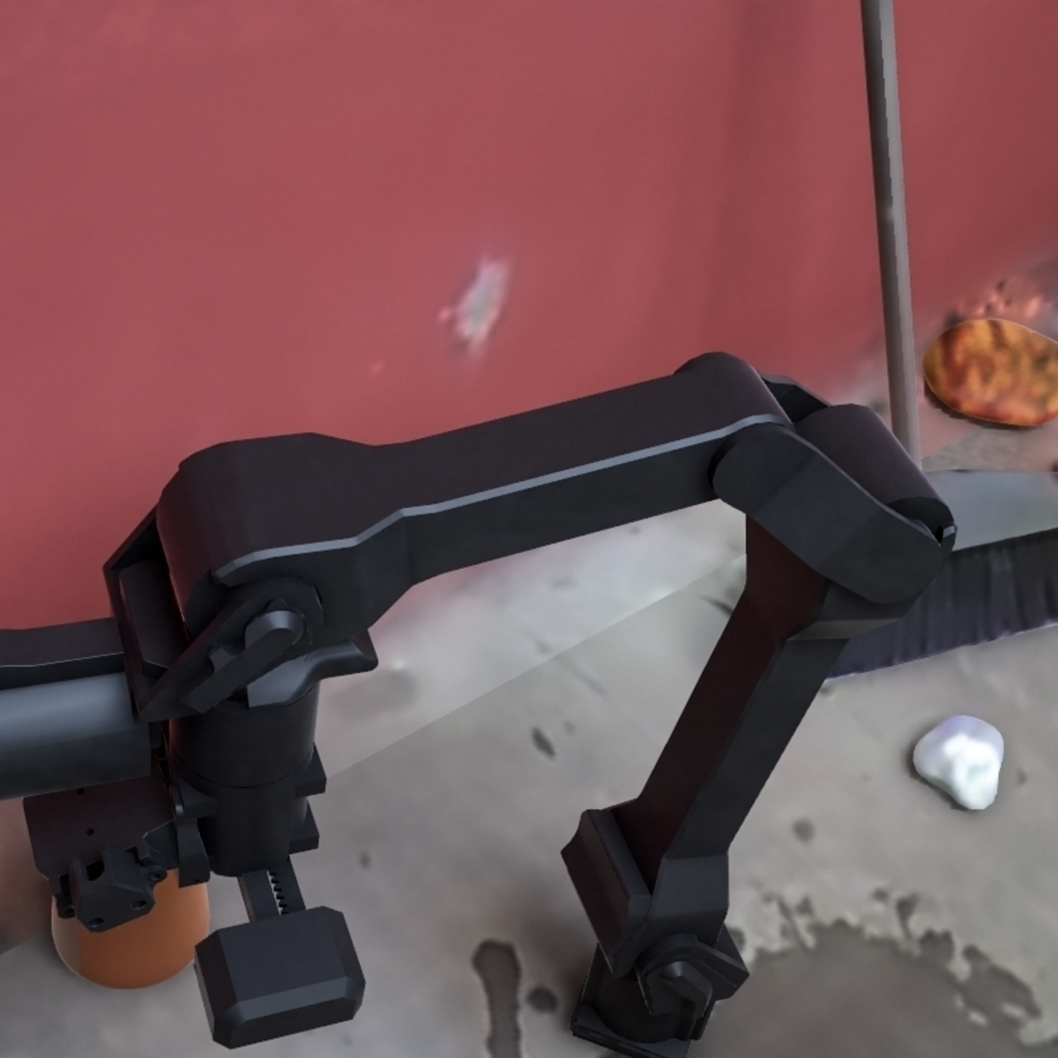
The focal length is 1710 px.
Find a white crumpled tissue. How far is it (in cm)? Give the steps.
Pixel: (974, 746)
Opposite edges: (930, 731), (998, 781)
Span in pixels = √((998 − 930)² + (781 − 731)²) = 84 px
Physical span ≈ 5.3 cm
Depth = focal length × physical span ÷ span in pixels = 1710 × 5.3 ÷ 84 = 107.9 cm
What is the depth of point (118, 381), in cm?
86.2
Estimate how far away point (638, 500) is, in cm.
62.5
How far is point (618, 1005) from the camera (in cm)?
90.8
